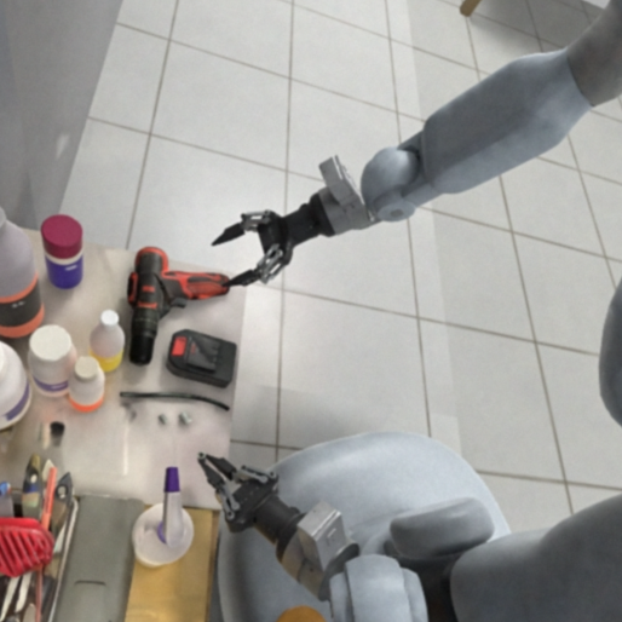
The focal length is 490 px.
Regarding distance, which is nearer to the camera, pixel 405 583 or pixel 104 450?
pixel 405 583

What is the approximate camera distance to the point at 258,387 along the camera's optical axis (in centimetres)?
115.4

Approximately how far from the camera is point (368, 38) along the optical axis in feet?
6.527

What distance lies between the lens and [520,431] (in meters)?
1.417

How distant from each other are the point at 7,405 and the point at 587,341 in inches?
66.24

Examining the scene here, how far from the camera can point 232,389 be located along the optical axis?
0.810m

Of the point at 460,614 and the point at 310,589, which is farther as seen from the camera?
the point at 460,614

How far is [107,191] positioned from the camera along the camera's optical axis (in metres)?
1.222

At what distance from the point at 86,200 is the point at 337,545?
3.400ft

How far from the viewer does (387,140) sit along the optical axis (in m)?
1.755

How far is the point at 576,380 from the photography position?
5.225 feet

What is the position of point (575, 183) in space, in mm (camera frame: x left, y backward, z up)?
(-1017, -2085, 496)

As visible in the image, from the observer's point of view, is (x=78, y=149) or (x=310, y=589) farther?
(x=78, y=149)

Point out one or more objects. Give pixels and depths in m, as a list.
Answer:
- white jar (0, 391): 0.551 m
- tall bottle (6, 282): 0.562 m

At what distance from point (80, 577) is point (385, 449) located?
1.846 feet

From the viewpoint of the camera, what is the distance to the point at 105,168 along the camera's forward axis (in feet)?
4.103

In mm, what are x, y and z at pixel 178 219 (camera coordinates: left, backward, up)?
(357, -1272, 242)

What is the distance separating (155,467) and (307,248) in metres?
0.840
